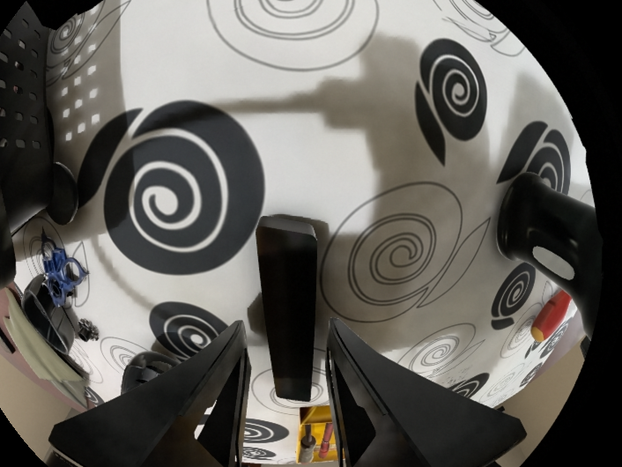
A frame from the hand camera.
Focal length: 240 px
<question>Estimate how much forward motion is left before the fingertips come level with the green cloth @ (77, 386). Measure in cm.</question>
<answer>1.1 centimeters</answer>
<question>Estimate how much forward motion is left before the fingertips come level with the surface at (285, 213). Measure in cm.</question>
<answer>0.9 centimeters</answer>
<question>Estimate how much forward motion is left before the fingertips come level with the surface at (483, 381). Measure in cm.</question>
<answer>1.1 centimeters</answer>
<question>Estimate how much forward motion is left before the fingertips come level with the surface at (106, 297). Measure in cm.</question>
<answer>1.1 centimeters</answer>
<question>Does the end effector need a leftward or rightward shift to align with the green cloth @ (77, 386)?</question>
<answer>left</answer>
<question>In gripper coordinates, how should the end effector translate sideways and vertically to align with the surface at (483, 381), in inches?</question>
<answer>right 7.7 inches / down 4.9 inches</answer>
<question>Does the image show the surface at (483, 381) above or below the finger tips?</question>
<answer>below</answer>
